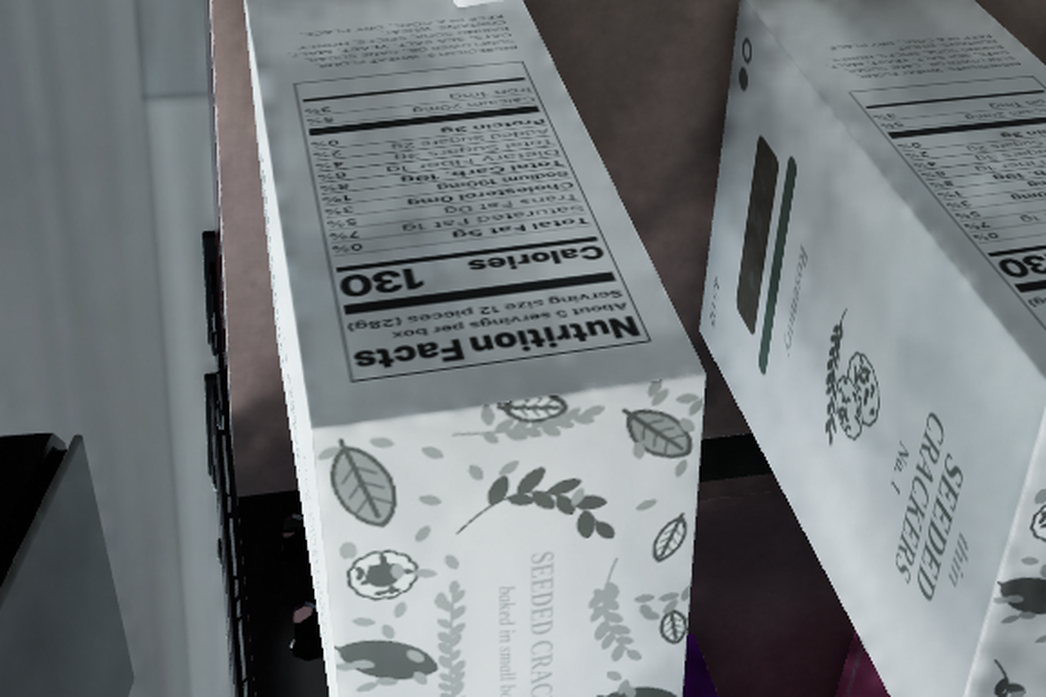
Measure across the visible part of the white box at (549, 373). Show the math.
True span ≈ 7.8 cm
Endpoints: (285, 400), (698, 359)
Span in pixels = √((698 - 285)² + (400 - 359)²) = 415 px
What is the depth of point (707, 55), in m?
0.43
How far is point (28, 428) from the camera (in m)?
0.54
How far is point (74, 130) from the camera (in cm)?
48.5
